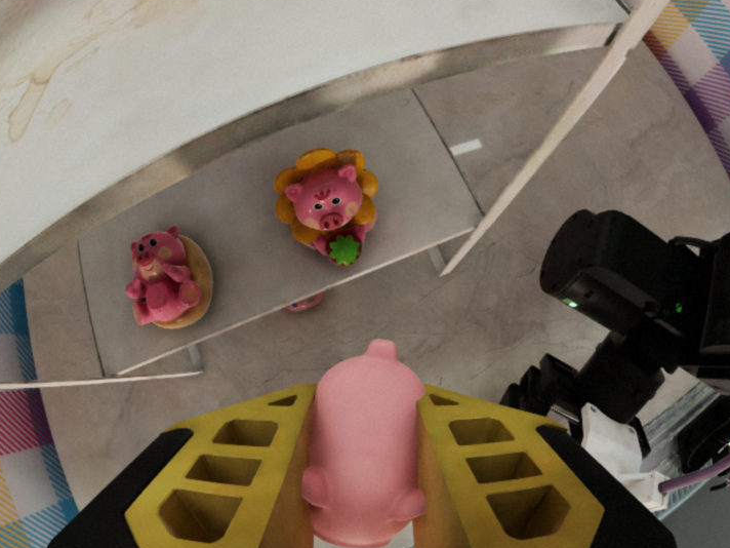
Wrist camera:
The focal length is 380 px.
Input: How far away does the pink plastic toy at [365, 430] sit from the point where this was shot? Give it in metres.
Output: roughly 0.071m
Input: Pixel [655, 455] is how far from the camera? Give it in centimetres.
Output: roughly 34.5cm
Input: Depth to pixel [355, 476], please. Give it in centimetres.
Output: roughly 6.6cm
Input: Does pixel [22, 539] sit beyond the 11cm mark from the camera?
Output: yes
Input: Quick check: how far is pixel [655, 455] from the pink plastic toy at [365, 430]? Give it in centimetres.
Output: roughly 49.9cm
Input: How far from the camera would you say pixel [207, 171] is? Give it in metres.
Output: roughly 0.250m
